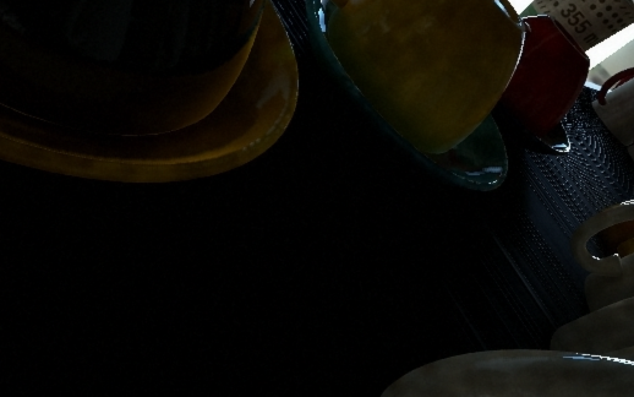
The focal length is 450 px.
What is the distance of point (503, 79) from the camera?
0.198 m

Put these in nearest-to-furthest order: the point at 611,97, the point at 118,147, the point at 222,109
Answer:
the point at 118,147, the point at 222,109, the point at 611,97

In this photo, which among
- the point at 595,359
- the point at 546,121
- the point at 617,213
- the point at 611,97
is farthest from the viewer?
the point at 611,97

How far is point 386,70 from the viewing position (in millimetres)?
189

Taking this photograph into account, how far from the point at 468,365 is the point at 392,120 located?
0.129 metres

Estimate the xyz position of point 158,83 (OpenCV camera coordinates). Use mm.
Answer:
(-36, -26, 101)

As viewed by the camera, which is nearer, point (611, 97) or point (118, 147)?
point (118, 147)

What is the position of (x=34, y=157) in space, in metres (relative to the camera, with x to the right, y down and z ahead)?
(-0.050, -0.007, 0.080)

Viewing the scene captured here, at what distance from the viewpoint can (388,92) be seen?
0.192 metres

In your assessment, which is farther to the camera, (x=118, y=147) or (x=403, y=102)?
(x=403, y=102)

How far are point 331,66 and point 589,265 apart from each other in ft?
0.632

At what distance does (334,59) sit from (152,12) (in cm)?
9.7

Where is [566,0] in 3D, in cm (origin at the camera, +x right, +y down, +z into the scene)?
(22.7, -18.1, 40.6)

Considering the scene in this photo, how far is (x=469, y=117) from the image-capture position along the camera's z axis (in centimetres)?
20.2

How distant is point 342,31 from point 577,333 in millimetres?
167

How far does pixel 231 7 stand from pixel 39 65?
0.042 meters

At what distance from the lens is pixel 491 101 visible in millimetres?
203

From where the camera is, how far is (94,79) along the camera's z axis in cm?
9.3

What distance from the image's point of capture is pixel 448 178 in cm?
18.6

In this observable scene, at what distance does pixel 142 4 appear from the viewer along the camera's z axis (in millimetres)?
87

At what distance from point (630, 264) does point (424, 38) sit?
179 mm

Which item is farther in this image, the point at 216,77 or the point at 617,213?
the point at 617,213

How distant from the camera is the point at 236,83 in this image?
15.1cm
